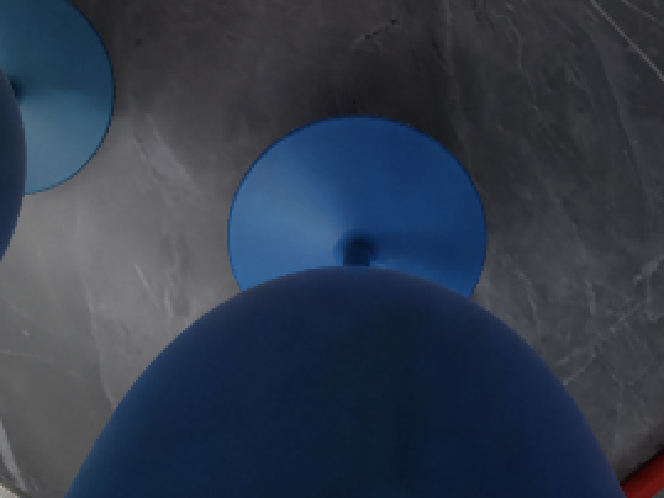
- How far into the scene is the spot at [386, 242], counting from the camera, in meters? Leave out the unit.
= 0.220
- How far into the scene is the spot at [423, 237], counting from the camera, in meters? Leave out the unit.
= 0.221
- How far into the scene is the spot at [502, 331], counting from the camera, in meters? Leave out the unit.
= 0.105
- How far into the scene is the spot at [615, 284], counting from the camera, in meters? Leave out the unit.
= 0.304
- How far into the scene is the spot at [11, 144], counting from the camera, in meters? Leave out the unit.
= 0.144
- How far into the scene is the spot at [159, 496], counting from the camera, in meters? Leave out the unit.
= 0.066
